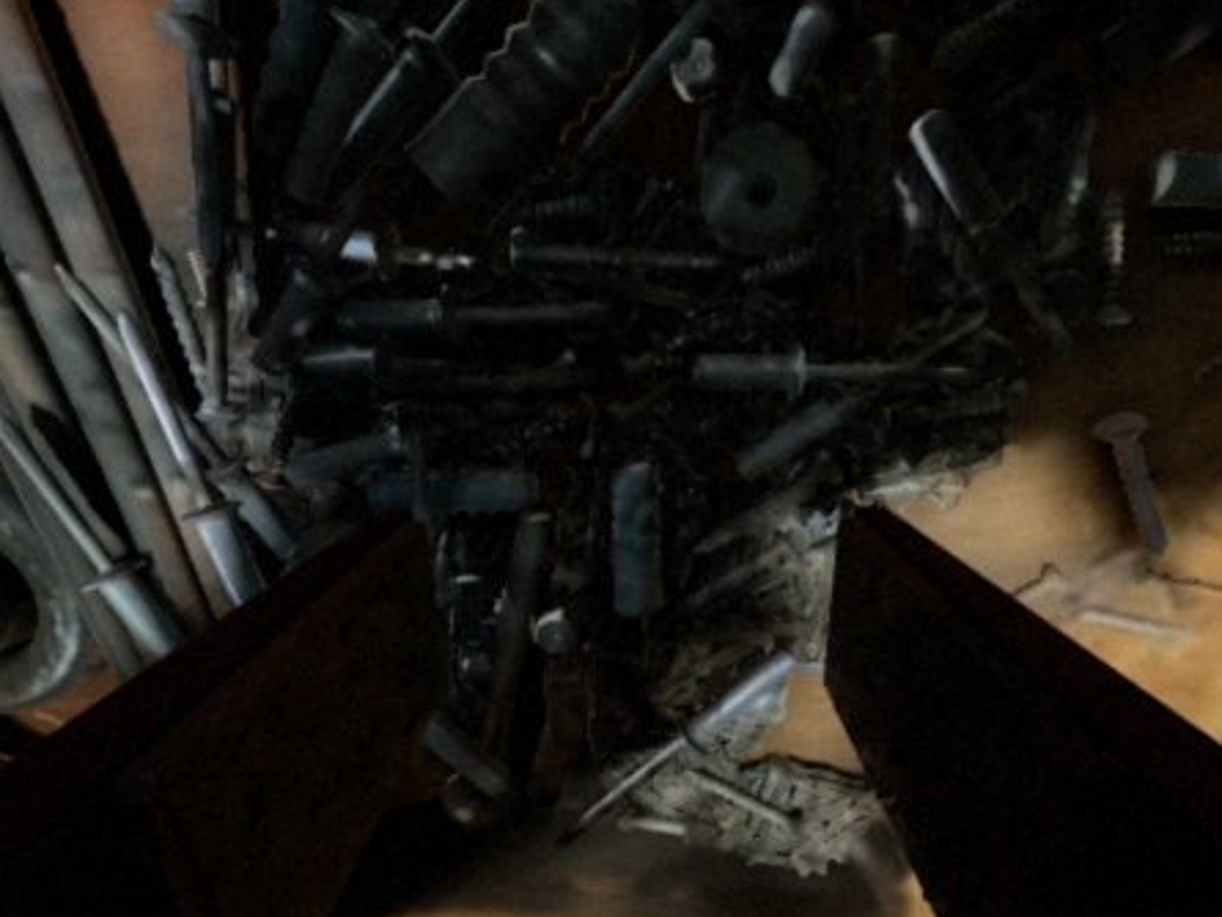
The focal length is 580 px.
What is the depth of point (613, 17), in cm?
7.5
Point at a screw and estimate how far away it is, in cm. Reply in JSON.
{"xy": [1110, 314], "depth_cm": 9.3}
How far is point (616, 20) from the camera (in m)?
0.075
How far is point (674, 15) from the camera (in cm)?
8.1
